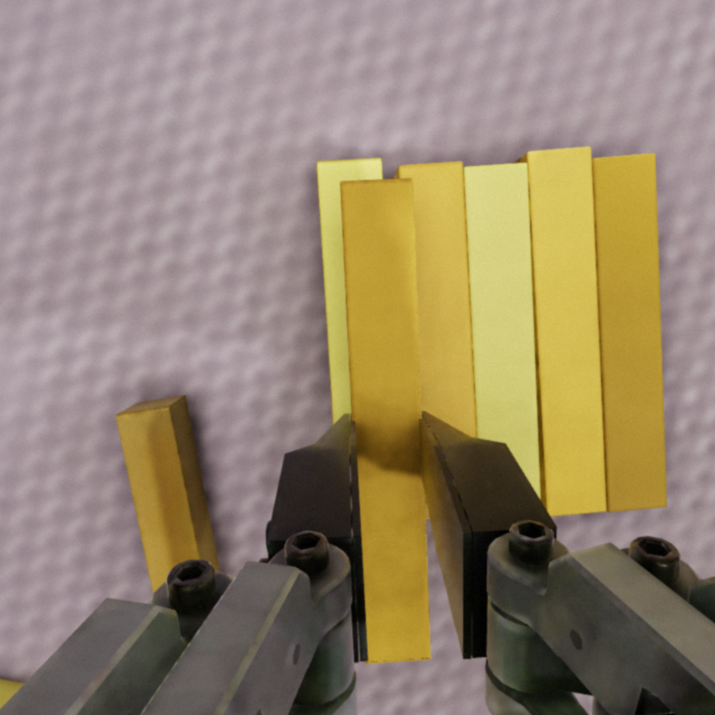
### The point at <539, 614> and the point at <323, 493>: which of them is farther from the lens? Tell me briefly.
I'd go with the point at <323, 493>.

### Work out whether the point at <130, 417> or the point at <59, 636> is the more distant one. Tell me briefly.
The more distant is the point at <59, 636>.

### Please compare the point at <101, 295> and the point at <561, 626> and say which is nearer to the camera. Tell me briefly.
The point at <561, 626>, I think.

### Tell me the distance from the camera to the point at <92, 579>. Roughly is fine. Tell me briefly.
19 centimeters, roughly.

### Please compute the straight-line distance between the point at <323, 493> and the point at <101, 295>. Roughly is fine. Tell me briefly.
Just about 12 centimeters.

### What's the spatial distance between the point at <59, 636> and the point at <539, 614>? Roughly is fine. Tell me briefly.
Close to 18 centimeters.

